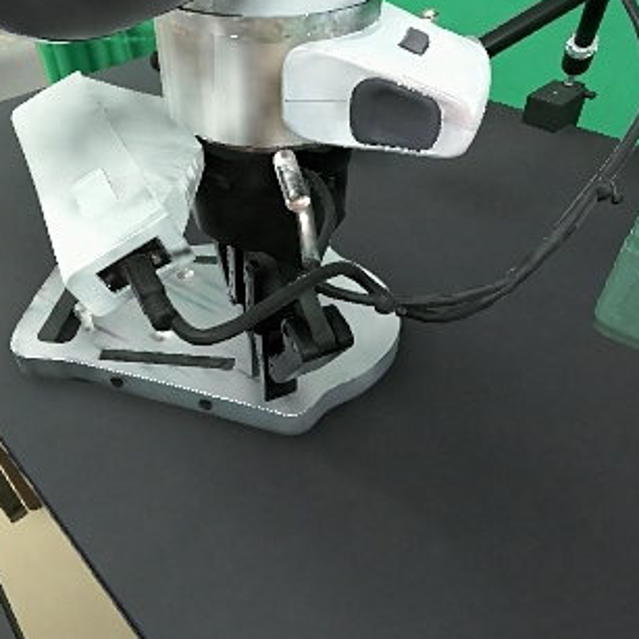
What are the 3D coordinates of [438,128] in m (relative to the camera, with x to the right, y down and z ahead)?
(0.040, -0.066, 0.198)

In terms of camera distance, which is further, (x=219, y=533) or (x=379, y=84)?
(x=219, y=533)

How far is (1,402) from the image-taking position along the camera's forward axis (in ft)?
1.292

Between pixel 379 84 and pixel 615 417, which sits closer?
pixel 379 84

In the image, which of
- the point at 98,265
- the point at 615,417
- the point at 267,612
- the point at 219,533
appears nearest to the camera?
the point at 98,265

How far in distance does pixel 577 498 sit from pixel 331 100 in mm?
281

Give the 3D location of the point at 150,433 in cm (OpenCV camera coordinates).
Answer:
(-11.1, 7.5, 38.0)

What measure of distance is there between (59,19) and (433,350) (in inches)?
14.14

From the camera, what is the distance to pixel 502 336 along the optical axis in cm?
45.3

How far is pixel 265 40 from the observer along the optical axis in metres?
0.185

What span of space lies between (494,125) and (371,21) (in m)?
0.561

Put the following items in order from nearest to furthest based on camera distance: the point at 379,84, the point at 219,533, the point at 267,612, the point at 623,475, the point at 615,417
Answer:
the point at 379,84 < the point at 267,612 < the point at 219,533 < the point at 623,475 < the point at 615,417

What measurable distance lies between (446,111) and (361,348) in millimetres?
233

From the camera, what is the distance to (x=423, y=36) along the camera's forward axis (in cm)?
21.4

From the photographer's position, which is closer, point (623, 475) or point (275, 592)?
point (275, 592)

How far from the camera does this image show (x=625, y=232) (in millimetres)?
555

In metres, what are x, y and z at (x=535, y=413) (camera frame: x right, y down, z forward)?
(0.142, 0.061, 0.402)

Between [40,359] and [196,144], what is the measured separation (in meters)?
0.251

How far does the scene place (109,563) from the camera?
1.048 ft

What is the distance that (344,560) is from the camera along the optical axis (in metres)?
0.326

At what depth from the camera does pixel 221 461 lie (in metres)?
0.368

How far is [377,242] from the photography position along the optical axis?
0.537 meters

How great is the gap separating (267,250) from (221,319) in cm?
18.4
